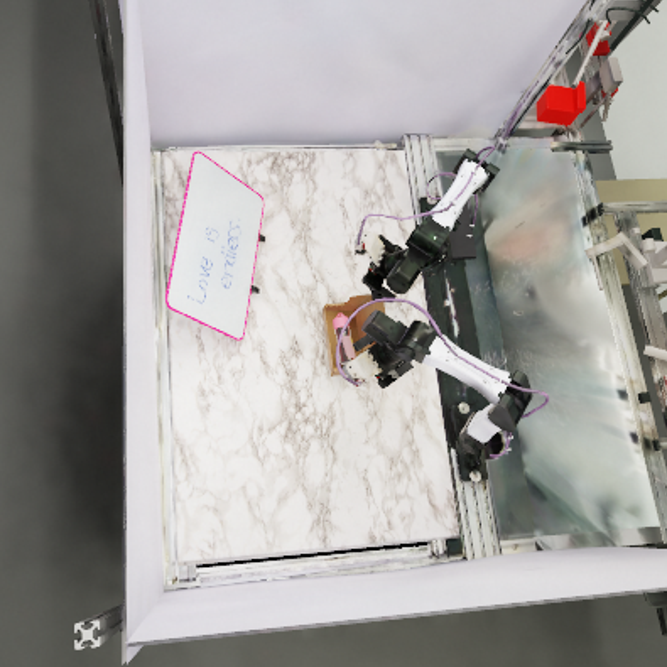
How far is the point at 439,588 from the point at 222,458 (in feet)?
2.526

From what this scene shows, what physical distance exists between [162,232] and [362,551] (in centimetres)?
100.0

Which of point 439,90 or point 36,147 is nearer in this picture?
point 439,90

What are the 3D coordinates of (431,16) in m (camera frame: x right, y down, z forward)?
(0.230, -0.746, 1.832)

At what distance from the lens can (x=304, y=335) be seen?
2130mm

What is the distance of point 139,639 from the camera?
3.401 ft

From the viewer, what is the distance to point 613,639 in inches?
111.21

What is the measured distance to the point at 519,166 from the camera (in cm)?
239.3

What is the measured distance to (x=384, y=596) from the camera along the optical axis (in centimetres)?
133.3

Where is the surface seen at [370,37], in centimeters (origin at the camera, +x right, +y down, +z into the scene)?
(9.0, -71.5, 188.5)

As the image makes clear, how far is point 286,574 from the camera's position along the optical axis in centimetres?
196.6

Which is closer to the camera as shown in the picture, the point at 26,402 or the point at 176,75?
the point at 176,75

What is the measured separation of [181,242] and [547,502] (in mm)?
1155

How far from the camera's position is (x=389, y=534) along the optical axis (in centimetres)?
202.0

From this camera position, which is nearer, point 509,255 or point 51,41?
point 509,255

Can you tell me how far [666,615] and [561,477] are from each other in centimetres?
41.8

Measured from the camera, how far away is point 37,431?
269.1 centimetres
